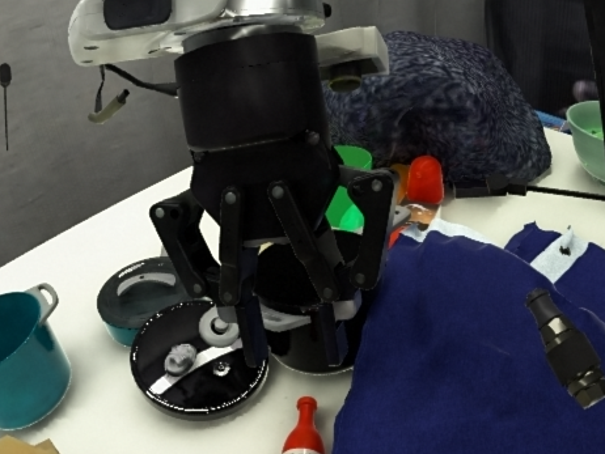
<question>Let me know the depth of the teal pot located at (4, 376).
A) 19 centimeters
B) 5 centimeters
C) 40 centimeters
D) 9 centimeters</question>
<answer>C</answer>
<question>Which sits in front relative to the camera, the point at (380, 349) or the point at (85, 335)?
A) the point at (85, 335)
B) the point at (380, 349)</question>
<answer>B</answer>
<question>Out of the point at (109, 360) and the point at (513, 166), which one is the farther away?
A) the point at (513, 166)
B) the point at (109, 360)</question>
<answer>A</answer>
<question>Range to the point at (214, 373)?
A) 44 centimeters
B) 71 centimeters</question>
<answer>A</answer>
<question>I'm trying to figure out how much farther back the point at (584, 37) is than the point at (276, 89). Any idea?
A) 110 centimeters
B) 219 centimeters</question>
<answer>A</answer>
